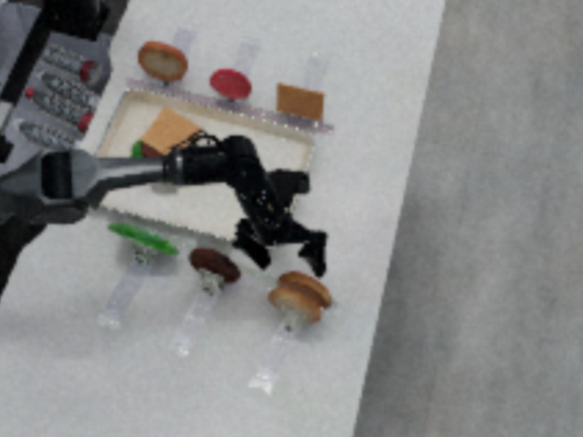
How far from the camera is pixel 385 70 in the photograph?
1.987 m

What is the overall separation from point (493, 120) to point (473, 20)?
14.09 inches

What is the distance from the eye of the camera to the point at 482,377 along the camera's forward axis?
248.5 centimetres

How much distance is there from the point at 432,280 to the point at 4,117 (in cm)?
122.4

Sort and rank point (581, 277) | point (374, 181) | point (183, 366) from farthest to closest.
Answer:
1. point (581, 277)
2. point (374, 181)
3. point (183, 366)

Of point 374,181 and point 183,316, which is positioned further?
point 374,181

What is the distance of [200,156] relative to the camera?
1.482m

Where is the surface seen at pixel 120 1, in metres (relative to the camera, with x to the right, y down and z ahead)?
(-0.452, -0.578, 2.769)

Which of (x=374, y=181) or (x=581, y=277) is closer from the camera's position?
(x=374, y=181)

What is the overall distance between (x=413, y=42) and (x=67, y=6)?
2.161 ft

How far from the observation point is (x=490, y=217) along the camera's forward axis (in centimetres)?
269.9

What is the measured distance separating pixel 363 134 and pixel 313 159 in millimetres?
109

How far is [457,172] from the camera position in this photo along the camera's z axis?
2761 millimetres

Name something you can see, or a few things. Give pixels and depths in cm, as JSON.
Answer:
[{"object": "clear plastic holder", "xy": [134, 272], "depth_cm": 176.2}]

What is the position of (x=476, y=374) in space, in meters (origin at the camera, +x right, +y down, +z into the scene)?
(0.449, 0.377, 2.488)

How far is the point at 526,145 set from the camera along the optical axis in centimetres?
281.1

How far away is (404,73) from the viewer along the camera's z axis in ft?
6.514

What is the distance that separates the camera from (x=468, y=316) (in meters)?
2.561
